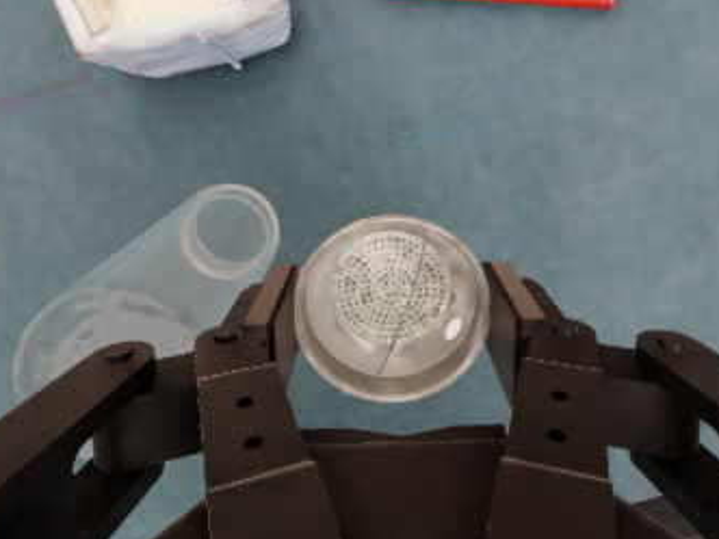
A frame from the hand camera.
- How far off is the surface at [341, 278] from whoever took this picture?
- 16 cm.
- Relative to the camera, is the surface at [414, 449] nearer than the small metal strainer at pixel [356, 330]?
- Yes.
- what is distance of the surface at [289, 211] to the camera
- 38 cm.
- Tell me how far into the scene the surface at [423, 369] sits, measured from the camera.
- 16 cm.
- i need the depth for the surface at [273, 308]
- 13 cm.
